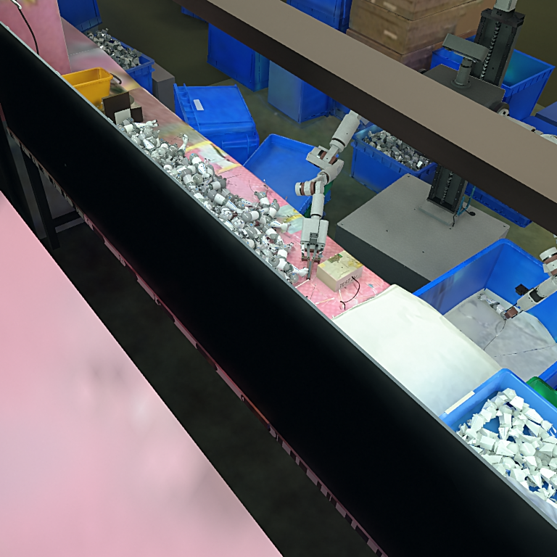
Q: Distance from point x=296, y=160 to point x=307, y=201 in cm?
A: roughly 36 cm
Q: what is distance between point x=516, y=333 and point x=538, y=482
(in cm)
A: My estimate is 96 cm.
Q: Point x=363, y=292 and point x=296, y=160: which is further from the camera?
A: Point x=296, y=160 lies farther out.
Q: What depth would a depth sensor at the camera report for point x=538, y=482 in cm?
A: Maybe 136 cm.
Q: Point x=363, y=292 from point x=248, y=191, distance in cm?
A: Looks like 65 cm.
